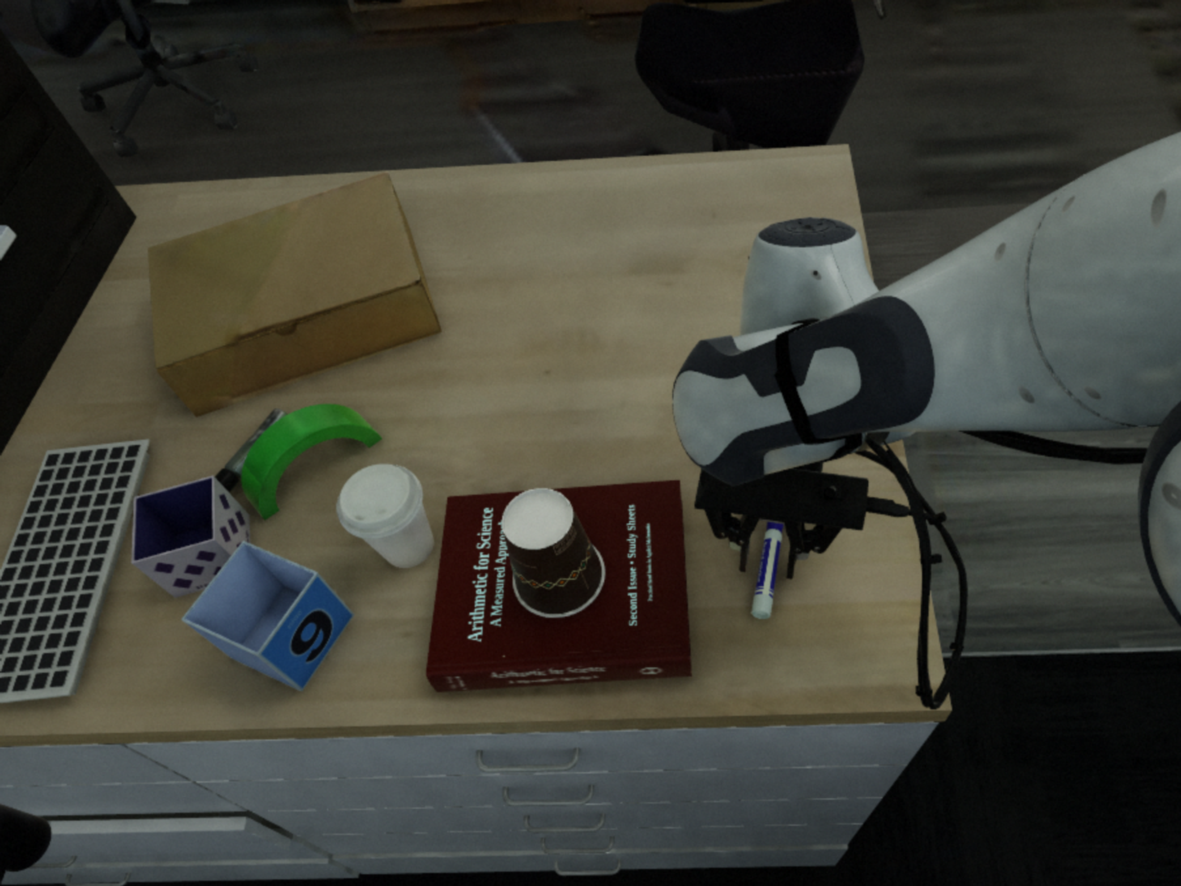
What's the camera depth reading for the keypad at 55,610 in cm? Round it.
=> Looks like 88 cm.
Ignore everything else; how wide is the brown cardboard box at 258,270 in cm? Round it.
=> Maybe 31 cm.
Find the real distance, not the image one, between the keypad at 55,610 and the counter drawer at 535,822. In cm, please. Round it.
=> That's roughly 62 cm.
